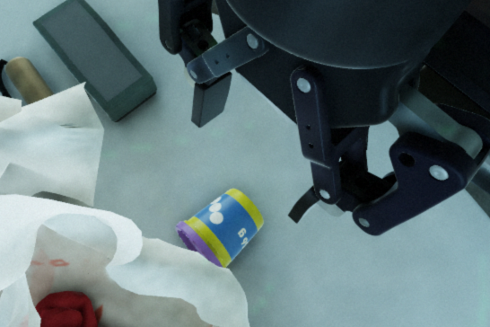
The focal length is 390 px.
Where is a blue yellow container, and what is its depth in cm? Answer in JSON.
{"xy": [231, 211], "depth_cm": 28.3}
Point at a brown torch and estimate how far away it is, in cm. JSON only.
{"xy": [22, 73], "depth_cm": 35.2}
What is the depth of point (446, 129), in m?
0.120
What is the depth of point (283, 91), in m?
0.151
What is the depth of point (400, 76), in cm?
11.2
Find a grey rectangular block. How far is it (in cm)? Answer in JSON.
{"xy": [84, 33], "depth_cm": 35.6}
